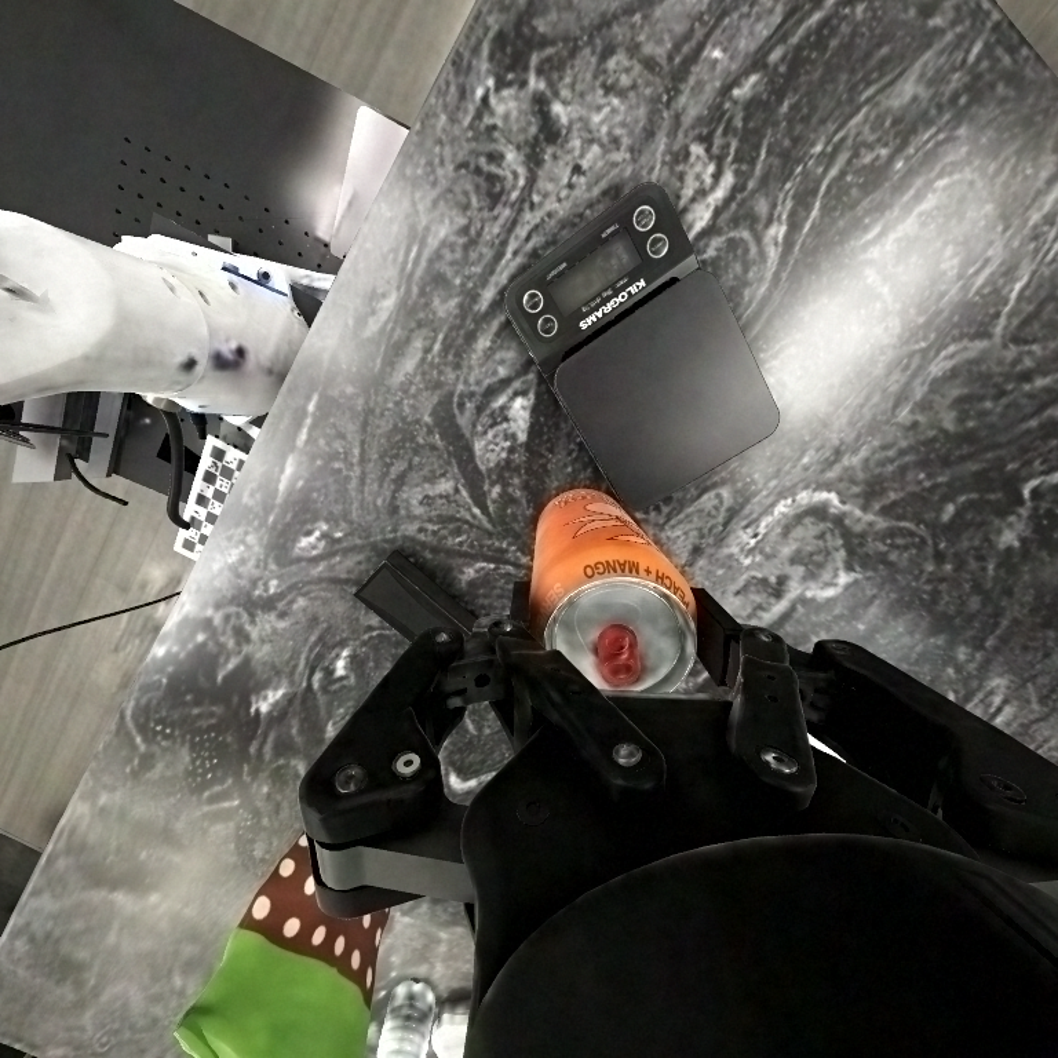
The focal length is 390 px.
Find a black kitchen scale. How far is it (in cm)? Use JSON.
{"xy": [685, 385], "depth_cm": 27.7}
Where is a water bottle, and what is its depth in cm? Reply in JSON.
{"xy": [411, 1025], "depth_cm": 48.5}
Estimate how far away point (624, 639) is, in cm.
13.9
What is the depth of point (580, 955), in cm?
3.5
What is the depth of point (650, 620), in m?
0.14
